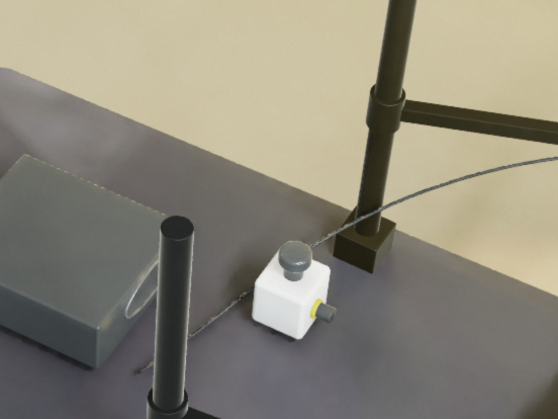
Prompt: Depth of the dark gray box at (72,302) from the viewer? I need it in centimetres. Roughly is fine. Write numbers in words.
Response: two hundred twenty-eight centimetres

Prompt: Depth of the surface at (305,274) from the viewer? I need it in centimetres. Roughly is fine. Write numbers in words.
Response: two hundred thirty-six centimetres

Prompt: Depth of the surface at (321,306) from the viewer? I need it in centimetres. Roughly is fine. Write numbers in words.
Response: two hundred thirty-six centimetres

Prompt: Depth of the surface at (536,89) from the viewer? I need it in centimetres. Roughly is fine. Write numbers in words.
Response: three hundred eighty-three centimetres

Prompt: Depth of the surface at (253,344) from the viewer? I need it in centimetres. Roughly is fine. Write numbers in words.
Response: two hundred thirty-eight centimetres

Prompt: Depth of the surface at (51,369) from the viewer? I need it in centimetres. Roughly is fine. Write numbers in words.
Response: two hundred thirty-three centimetres

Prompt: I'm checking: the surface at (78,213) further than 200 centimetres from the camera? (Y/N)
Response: Y

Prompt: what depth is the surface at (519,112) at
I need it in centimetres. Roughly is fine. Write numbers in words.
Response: three hundred seventy-eight centimetres

